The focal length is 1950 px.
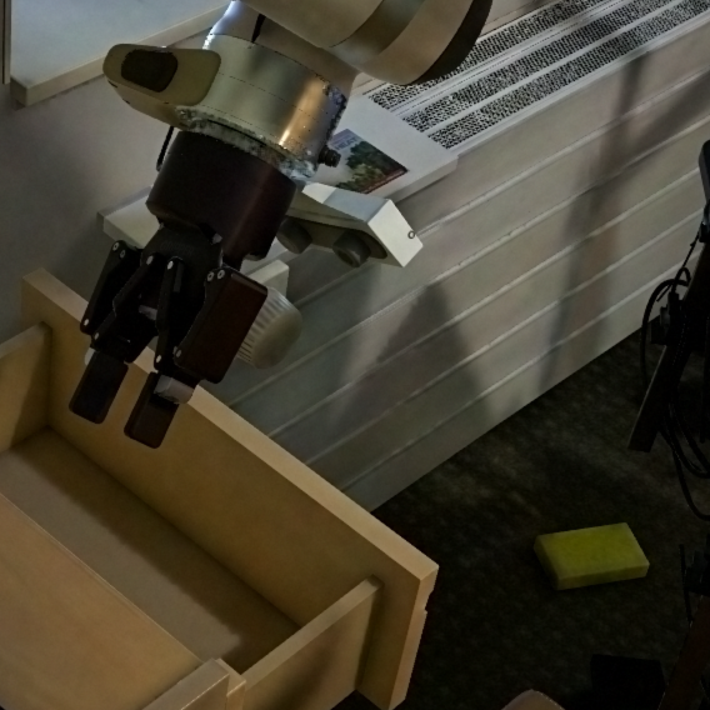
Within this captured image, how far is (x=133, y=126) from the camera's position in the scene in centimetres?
156.1

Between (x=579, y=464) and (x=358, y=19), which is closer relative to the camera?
(x=358, y=19)

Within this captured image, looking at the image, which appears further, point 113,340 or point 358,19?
point 113,340

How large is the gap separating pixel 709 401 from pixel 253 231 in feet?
1.903

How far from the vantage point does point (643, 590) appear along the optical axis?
2200 millimetres

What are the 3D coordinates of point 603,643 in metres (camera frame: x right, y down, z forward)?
(0.271, 0.315, 2.133)

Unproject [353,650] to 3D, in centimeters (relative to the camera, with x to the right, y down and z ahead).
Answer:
(-0.1, 19.7, 130.1)

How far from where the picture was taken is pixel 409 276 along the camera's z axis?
5.796 feet

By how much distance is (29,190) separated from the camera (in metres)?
1.508

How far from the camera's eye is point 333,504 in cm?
129.1

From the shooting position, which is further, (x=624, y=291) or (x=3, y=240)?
(x=624, y=291)

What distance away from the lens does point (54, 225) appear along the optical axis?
5.103 ft

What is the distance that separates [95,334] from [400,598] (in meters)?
0.294

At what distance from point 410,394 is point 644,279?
40.6 centimetres

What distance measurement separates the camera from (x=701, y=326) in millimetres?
1473

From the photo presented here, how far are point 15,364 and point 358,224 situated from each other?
402 millimetres

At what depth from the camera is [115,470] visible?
1444 mm
